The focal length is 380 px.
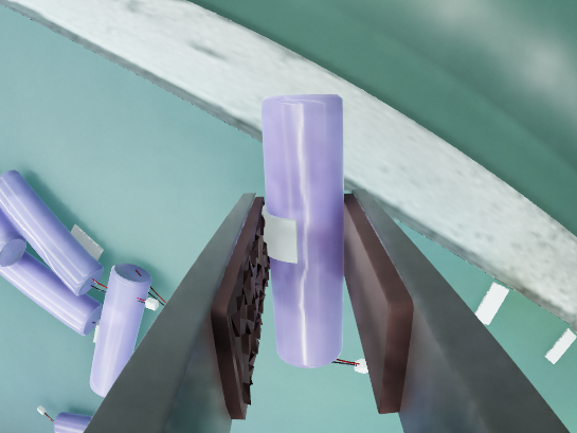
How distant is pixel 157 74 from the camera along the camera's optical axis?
0.475 feet

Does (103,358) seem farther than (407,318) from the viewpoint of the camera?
Yes

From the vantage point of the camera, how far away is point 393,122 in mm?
143

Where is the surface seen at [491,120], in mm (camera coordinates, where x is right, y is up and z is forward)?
(102, 48, 169)

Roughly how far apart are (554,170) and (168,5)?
20.8 cm

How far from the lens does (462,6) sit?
0.160 meters

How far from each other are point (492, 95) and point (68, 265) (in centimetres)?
21.3

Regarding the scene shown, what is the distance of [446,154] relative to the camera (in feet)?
0.470

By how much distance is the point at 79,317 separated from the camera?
5.79 inches

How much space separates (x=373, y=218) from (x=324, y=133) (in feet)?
0.065

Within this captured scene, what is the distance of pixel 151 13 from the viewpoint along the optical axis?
0.461ft

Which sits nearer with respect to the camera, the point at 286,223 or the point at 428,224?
the point at 286,223

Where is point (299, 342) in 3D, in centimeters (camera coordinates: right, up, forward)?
(0.2, -3.1, 9.0)

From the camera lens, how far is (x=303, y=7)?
166 mm

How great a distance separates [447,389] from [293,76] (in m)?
0.132

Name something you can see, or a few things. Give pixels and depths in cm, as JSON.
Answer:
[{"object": "cylinder", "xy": [318, 235], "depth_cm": 8.2}]

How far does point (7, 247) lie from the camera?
0.447 feet

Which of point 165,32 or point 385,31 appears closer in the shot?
point 165,32
